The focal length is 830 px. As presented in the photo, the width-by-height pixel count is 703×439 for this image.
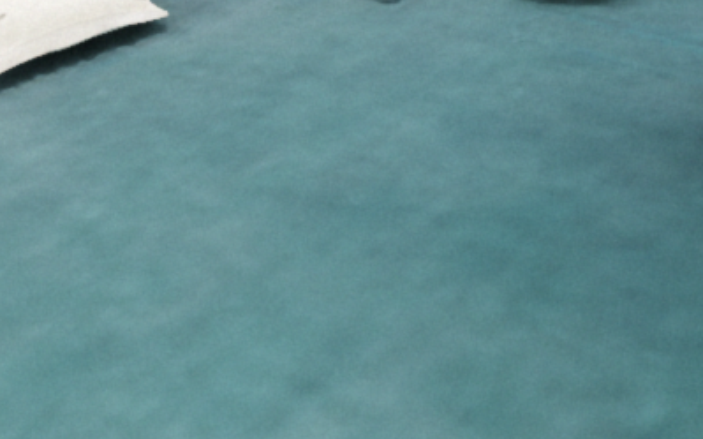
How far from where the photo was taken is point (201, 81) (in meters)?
0.389

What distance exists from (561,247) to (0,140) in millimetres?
257

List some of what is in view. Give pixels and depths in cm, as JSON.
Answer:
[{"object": "white soft package", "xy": [36, 16], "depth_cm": 42.8}]

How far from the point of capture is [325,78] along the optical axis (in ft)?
1.212

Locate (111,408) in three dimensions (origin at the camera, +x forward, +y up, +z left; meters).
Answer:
(0.234, -0.052, 0.065)

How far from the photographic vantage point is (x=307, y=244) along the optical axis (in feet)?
0.905

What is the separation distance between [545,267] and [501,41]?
0.506 feet

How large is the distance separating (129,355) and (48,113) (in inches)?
7.18

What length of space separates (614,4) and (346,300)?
0.215 m

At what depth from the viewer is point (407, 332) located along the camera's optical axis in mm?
235

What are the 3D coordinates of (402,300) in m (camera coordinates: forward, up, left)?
(0.245, -0.024, -0.015)

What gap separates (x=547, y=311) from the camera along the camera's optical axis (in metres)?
0.231

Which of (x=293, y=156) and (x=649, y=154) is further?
(x=293, y=156)

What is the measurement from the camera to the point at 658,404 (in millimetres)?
198

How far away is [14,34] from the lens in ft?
1.398

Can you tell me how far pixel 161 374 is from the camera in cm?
24.0

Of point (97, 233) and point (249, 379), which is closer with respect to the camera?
point (249, 379)

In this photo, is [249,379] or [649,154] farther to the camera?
[649,154]
